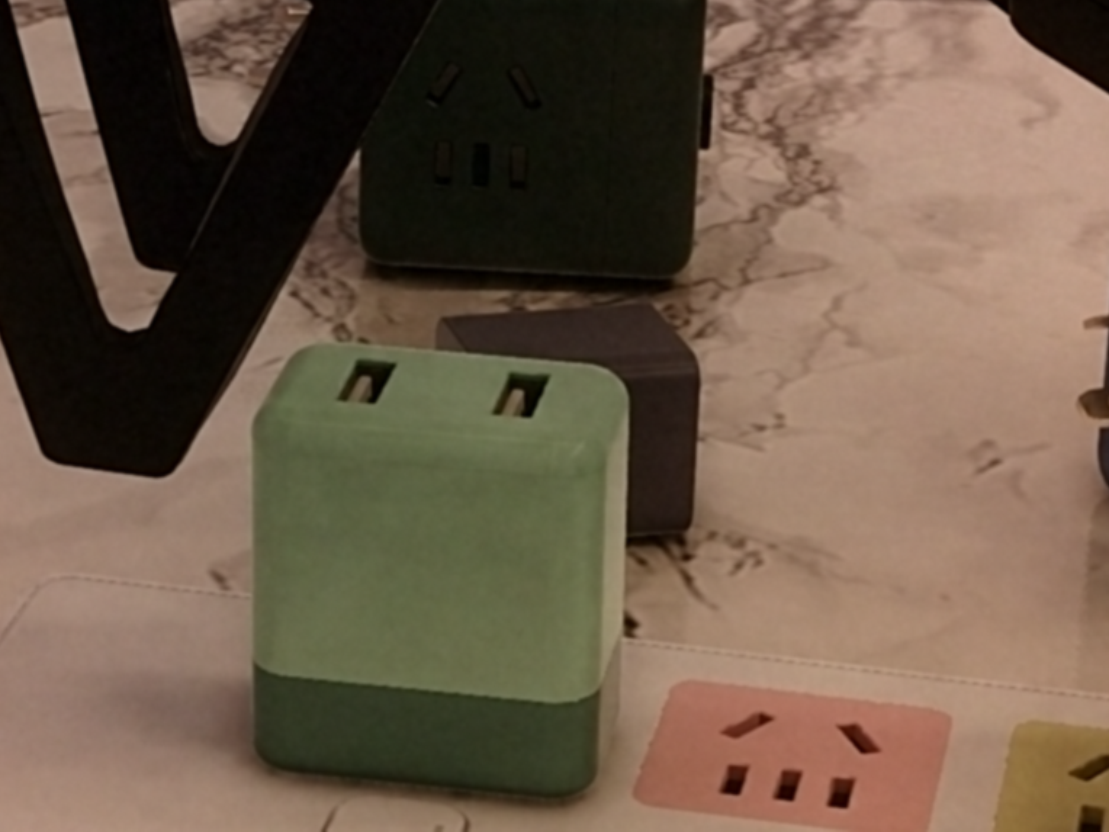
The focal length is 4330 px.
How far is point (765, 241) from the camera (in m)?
0.771
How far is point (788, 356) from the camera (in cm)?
71.9
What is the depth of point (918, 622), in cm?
62.3
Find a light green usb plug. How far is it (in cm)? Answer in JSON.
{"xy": [404, 474], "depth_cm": 48.6}
